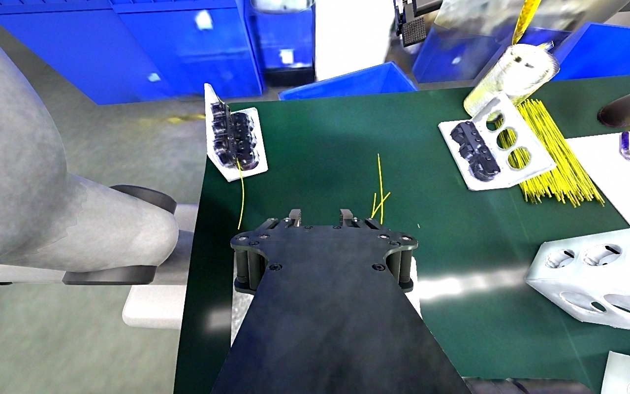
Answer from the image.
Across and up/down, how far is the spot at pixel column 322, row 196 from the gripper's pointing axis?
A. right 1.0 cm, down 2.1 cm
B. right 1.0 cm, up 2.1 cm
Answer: A
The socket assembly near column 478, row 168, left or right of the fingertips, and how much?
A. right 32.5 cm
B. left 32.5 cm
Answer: A
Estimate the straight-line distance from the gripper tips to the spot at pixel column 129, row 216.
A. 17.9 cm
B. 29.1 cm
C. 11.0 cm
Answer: B
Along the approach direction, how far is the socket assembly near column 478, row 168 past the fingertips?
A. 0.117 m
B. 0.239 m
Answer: B
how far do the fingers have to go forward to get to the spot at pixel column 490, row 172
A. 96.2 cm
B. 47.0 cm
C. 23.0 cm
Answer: C
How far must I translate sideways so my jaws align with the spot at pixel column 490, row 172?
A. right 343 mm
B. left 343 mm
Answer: A
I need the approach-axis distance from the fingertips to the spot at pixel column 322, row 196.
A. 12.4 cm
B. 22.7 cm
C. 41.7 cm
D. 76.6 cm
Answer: B
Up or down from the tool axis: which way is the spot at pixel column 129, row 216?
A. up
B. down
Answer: B
